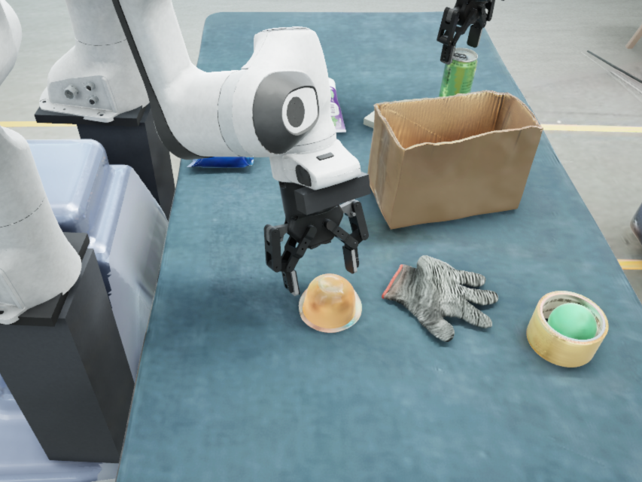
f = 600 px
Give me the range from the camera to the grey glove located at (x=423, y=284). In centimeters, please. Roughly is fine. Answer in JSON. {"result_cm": 87}
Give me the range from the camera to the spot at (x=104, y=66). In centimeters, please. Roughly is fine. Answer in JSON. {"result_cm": 113}
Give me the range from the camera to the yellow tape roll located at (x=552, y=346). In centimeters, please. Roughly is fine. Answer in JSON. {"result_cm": 80}
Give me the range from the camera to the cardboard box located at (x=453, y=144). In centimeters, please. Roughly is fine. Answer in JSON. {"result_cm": 90}
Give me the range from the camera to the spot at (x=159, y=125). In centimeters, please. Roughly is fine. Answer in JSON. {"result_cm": 68}
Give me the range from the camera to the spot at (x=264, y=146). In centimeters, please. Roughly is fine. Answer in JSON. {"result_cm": 64}
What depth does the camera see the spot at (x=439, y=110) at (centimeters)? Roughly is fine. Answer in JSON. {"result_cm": 102}
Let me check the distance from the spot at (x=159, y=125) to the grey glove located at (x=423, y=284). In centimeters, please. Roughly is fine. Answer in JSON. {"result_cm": 43}
